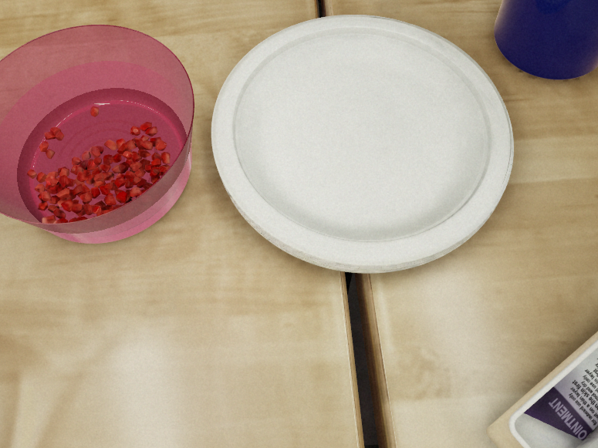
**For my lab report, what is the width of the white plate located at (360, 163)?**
around 0.152 m

